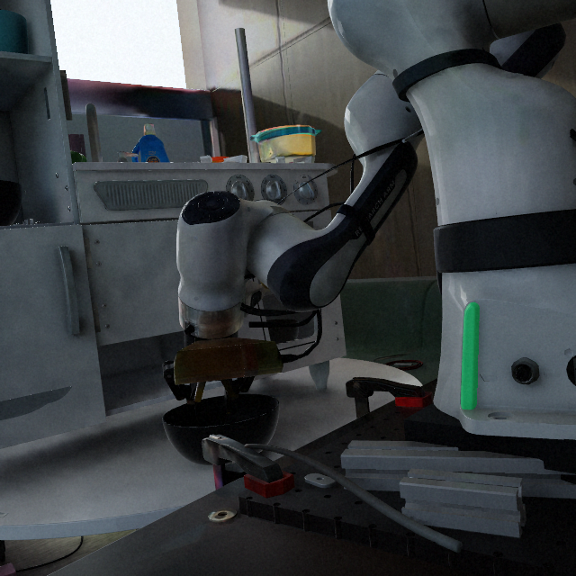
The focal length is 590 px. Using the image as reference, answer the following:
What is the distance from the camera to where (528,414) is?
1.271 feet

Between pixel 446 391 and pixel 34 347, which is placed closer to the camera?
pixel 446 391

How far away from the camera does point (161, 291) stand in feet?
3.11

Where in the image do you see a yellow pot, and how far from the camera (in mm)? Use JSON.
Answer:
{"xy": [292, 148], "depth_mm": 1188}

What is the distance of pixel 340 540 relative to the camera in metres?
0.37

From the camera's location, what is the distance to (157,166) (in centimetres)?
94.3

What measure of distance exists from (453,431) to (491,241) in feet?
0.44

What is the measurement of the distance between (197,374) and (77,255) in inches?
11.10

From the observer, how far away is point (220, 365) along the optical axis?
733mm

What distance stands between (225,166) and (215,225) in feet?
1.20

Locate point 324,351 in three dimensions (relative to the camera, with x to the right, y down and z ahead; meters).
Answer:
(0.071, 0.124, 1.151)

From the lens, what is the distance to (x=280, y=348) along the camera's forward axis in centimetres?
108.6

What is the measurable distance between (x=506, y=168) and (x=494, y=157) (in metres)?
0.01

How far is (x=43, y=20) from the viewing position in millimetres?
867

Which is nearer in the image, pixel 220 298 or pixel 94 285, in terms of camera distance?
pixel 220 298

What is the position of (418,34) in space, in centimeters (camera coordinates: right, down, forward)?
(9.3, -18.1, 42.1)

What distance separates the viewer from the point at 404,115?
2.477ft

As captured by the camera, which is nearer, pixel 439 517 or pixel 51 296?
pixel 439 517
